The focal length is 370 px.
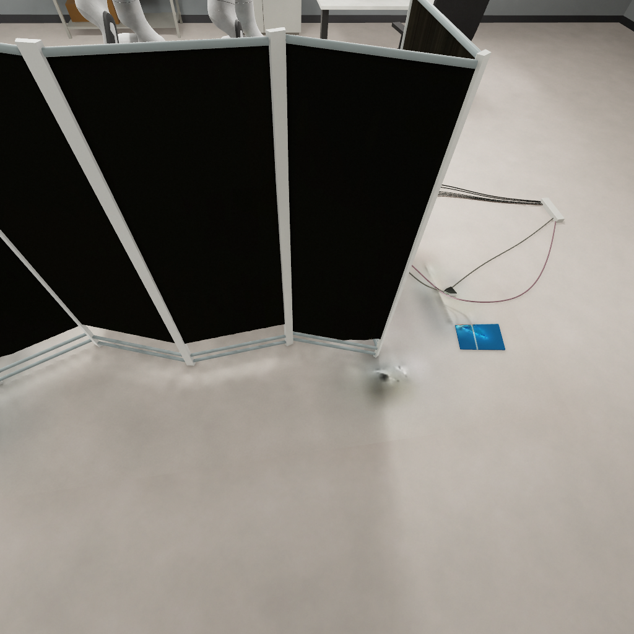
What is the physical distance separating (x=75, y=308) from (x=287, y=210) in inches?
44.55

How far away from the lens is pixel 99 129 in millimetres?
932

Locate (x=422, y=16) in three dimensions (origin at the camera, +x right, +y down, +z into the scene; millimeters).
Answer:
(317, -903, 1111)

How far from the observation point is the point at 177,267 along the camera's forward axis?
4.509 ft

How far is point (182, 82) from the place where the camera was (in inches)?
35.33

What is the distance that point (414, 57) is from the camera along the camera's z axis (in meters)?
0.86

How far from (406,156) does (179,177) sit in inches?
26.23

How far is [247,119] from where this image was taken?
3.308 ft

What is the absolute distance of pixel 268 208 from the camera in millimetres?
1265

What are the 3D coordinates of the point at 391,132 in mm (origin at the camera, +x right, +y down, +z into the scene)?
(205, -507, 1015)

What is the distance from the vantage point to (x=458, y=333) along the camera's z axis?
2141mm

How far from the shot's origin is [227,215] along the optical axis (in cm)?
124.3

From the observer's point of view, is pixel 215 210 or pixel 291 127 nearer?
pixel 291 127

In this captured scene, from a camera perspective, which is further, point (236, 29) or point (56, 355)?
point (56, 355)

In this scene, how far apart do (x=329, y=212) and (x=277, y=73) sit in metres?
0.45

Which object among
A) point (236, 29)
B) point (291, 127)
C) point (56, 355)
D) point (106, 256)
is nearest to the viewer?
point (291, 127)

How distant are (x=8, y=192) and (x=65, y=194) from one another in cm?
21.1

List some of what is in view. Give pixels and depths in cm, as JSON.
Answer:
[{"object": "folding screen", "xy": [280, 154], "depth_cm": 111.2}, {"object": "flat blue rectangle", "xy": [466, 332], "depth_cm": 214.6}]
